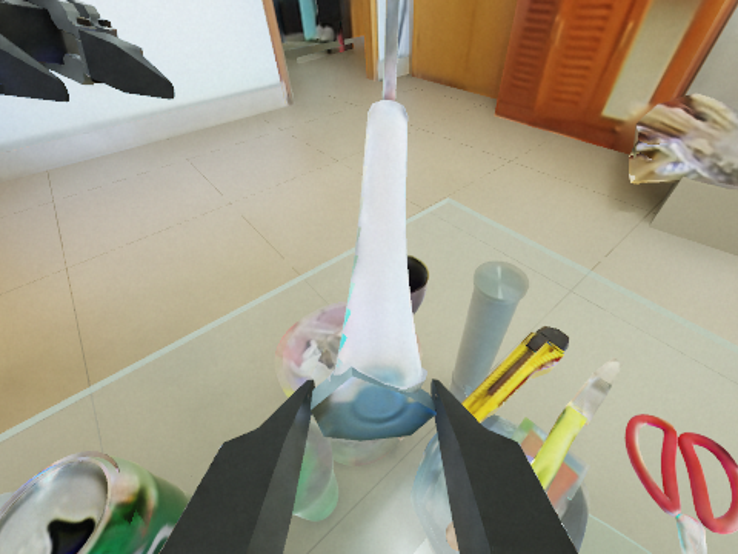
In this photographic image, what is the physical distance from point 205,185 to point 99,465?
159.4cm

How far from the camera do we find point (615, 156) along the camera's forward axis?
4.895 feet

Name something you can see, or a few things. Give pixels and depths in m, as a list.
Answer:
- yellow utility knife (540,343): 0.309 m
- red scissors (671,496): 0.223 m

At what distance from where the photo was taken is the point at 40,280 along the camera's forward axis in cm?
111.6

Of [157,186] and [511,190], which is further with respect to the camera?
[157,186]

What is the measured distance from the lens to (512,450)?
2.42 inches

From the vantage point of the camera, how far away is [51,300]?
1.044 metres

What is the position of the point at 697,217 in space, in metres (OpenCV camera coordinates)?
(1.083, -0.196, 0.996)

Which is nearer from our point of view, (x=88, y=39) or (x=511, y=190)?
(x=88, y=39)

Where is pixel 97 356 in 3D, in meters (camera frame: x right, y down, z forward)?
(-0.727, 0.212, 0.880)

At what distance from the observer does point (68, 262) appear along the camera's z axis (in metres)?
1.178

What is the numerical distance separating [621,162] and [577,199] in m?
0.455

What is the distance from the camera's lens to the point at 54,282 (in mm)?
1106

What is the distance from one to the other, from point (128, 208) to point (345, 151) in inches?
40.87

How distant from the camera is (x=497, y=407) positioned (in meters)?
0.272

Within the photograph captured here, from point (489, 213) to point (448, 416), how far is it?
127.5 cm

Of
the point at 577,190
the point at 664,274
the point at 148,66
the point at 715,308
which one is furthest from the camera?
the point at 577,190

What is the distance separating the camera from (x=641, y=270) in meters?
0.962
